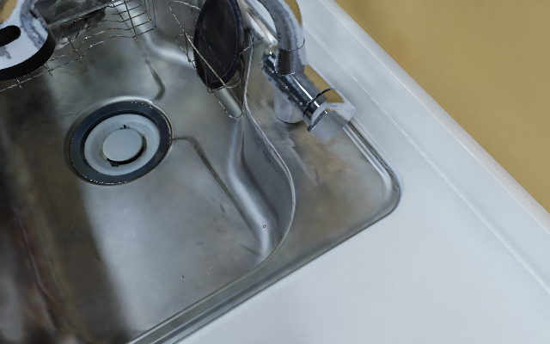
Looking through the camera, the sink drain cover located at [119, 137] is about 727 millimeters away.
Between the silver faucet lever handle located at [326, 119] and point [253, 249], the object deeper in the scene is point [253, 249].
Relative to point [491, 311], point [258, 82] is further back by 162 millimeters.
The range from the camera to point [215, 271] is 578 millimeters.
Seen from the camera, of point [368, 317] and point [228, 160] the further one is point [228, 160].
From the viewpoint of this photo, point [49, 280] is 551 millimeters away.
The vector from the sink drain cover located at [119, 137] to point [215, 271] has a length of 341 millimeters.
